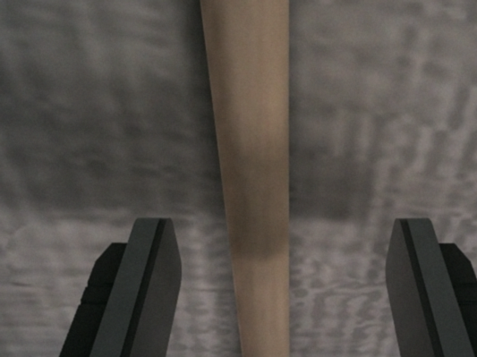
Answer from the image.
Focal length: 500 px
[request] Find the left/right offset of the spot at pixel 15,191 relative to the tips of the gripper.
1. 6.4 cm left
2. 6.4 cm right
[reply] 1
[request] Is the spot at pixel 156,61 left or right of the gripper, and by how much?
1. 2.5 cm right
2. 2.5 cm left
[reply] 2
[request] Lateral offset, tool tip to the spot at pixel 370,26?
[reply] 1.7 cm right
[request] How far is the spot at pixel 15,191 beyond where the jaws currently end, along the gripper axis?
[reply] 1.6 cm
[request] Tell me the along-axis distance from the gripper's tips to the spot at pixel 156,61.
1. 3.5 cm
2. 7.4 cm
3. 15.3 cm
4. 1.7 cm
[reply] 4
